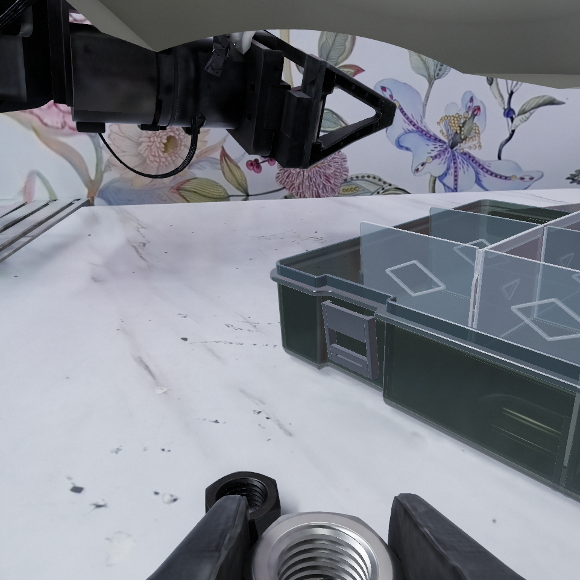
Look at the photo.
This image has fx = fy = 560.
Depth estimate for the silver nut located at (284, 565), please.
9.3 centimetres

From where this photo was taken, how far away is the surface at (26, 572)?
16.8 centimetres

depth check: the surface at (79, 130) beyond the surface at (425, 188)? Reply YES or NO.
NO

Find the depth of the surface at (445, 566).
6.7 centimetres

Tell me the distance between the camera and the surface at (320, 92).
33.0 centimetres

